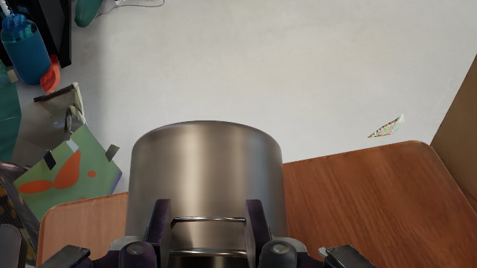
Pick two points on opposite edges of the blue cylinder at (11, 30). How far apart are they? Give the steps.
Physical size ≈ 11.2 cm
Endpoints: (0, 36), (32, 22)
Size in pixels = √((32 − 0)² + (36 − 22)²) = 35 px
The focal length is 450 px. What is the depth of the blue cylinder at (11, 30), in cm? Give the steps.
Depth = focal length × physical size / size in pixels = 450 × 11.2 / 35 = 144.0 cm
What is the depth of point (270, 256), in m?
0.148
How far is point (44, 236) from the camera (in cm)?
36.3
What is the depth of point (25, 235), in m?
1.037
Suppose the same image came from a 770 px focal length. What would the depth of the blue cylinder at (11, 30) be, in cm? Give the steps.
Depth = focal length × physical size / size in pixels = 770 × 11.2 / 35 = 246.4 cm
